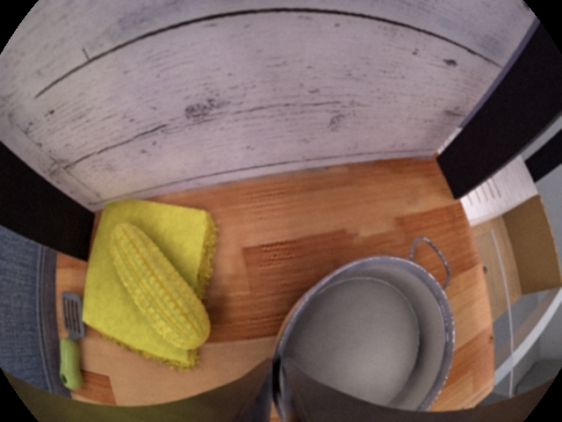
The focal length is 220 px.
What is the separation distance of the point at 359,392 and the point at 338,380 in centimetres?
1.7

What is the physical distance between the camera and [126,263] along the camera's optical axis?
4.09 inches

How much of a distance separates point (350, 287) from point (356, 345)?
0.108 ft

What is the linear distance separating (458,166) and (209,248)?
0.715 ft

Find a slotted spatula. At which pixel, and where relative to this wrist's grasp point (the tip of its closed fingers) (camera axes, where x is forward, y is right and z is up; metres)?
[69, 345], offset (0.016, -0.167, -0.042)

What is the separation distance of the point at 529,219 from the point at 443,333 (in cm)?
40.6

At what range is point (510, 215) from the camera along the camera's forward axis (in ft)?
0.901

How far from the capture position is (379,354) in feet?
0.318

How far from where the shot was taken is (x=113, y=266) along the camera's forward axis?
0.128m

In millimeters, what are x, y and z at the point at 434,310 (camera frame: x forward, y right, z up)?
(97, 88, -57)

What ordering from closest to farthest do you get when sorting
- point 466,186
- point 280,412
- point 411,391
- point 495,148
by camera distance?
point 280,412 → point 411,391 → point 495,148 → point 466,186

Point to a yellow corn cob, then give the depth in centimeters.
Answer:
(137, 262), 10.4 centimeters

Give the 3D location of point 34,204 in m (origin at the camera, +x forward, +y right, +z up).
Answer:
(0.079, -0.160, 0.004)

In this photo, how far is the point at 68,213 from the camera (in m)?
0.115

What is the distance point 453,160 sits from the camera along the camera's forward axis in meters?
0.157

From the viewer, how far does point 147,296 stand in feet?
0.315

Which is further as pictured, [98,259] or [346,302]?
[98,259]

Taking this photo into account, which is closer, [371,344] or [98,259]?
[371,344]

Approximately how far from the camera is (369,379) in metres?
0.091
